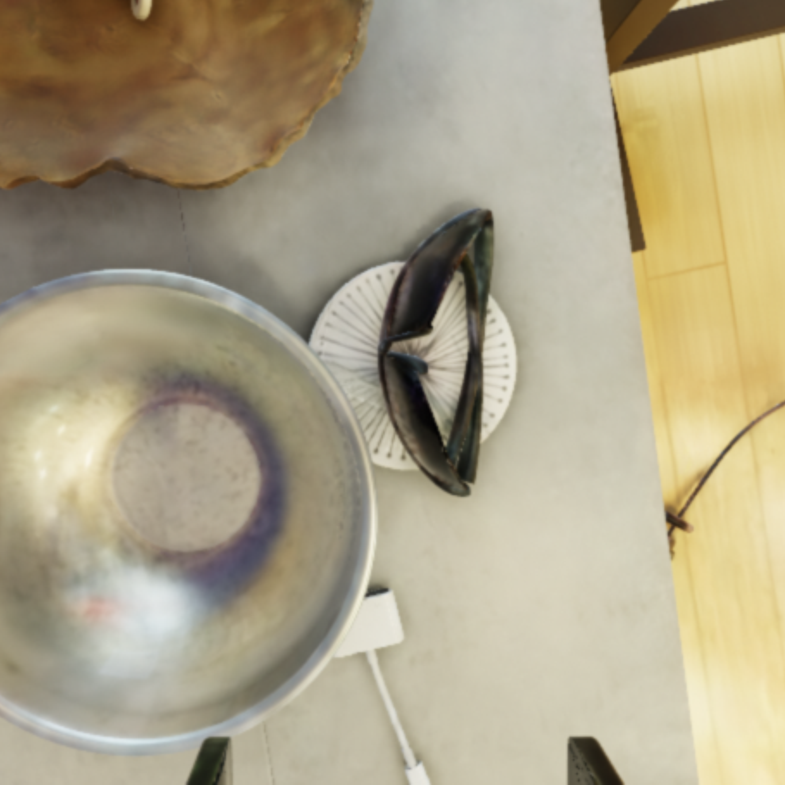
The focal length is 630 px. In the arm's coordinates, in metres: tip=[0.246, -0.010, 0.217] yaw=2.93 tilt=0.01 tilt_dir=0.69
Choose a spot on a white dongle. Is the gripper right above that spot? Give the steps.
White dongle: at (364, 628)
Going straight down, the gripper lands at: (380, 550)
Error right in the picture ≈ -0.008 m
Error up in the picture ≈ -0.038 m
Picture right, in the arm's axes = (cos(yaw), sin(yaw)) = (cos(2.93), sin(2.93)) = (-0.978, 0.210)
Picture up, in the arm's axes = (-sin(yaw), cos(yaw)) = (-0.210, -0.978)
Move = error right × picture right + error up × picture up = -0.008 × (-0.978, 0.210) + (-0.038) × (-0.210, -0.978) = (0.016, 0.035) m
Target = tip + move = (0.246, -0.010) + (0.016, 0.035) = (0.262, 0.025) m
Length of the move = √(0.016² + 0.035²) = 0.038 m
Lined up (within 0.02 m)? 0.038 ≥ 0.02, so no
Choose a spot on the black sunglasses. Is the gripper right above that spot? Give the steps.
Black sunglasses: at (425, 442)
Going straight down, the gripper lands at: (380, 550)
Error right in the picture ≈ 0.019 m
Error up in the picture ≈ 0.062 m
Picture right, in the arm's axes = (cos(yaw), sin(yaw)) = (cos(2.93), sin(2.93)) = (-0.978, 0.210)
Picture up, in the arm's axes = (-sin(yaw), cos(yaw)) = (-0.210, -0.978)
Move = error right × picture right + error up × picture up = 0.019 × (-0.978, 0.210) + 0.062 × (-0.210, -0.978) = (-0.032, -0.057) m
Target = tip + move = (0.246, -0.010) + (-0.032, -0.057) = (0.214, -0.067) m
Length of the move = √((-0.032)² + (-0.057)²) = 0.065 m
Lined up (within 0.02 m)? 0.065 ≥ 0.02, so no
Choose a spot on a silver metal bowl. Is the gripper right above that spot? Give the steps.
Silver metal bowl: at (121, 435)
Going straight down, the gripper lands at: (380, 550)
Error right in the picture ≈ -0.133 m
Error up in the picture ≈ 0.060 m
Picture right, in the arm's axes = (cos(yaw), sin(yaw)) = (cos(2.93), sin(2.93)) = (-0.978, 0.210)
Picture up, in the arm's axes = (-sin(yaw), cos(yaw)) = (-0.210, -0.978)
Move = error right × picture right + error up × picture up = -0.133 × (-0.978, 0.210) + 0.060 × (-0.210, -0.978) = (0.117, -0.087) m
Target = tip + move = (0.246, -0.010) + (0.117, -0.087) = (0.363, -0.097) m
Length of the move = √(0.117² + (-0.087)²) = 0.146 m
Lined up (within 0.02 m)? 0.146 ≥ 0.02, so no
